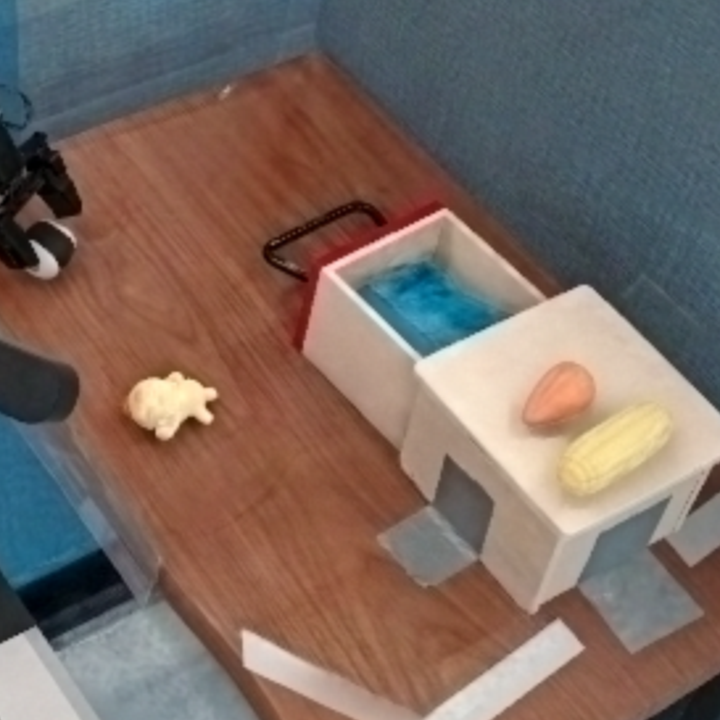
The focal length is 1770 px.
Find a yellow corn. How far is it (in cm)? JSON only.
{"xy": [586, 454], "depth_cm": 103.5}
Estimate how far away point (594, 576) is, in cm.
113.9
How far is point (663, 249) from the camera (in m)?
1.22
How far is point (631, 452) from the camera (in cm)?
104.6
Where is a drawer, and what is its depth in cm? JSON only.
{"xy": [338, 357], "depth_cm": 121.5}
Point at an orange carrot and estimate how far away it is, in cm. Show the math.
Location: (557, 386)
Edge pixels: (530, 427), (588, 369)
Size in the image = √((588 − 530)² + (427 − 369)²) = 82 px
Real size ≈ 5.0 cm
Depth = focal length × real size / size in the image = 1770 × 5.0 / 82 = 107.9 cm
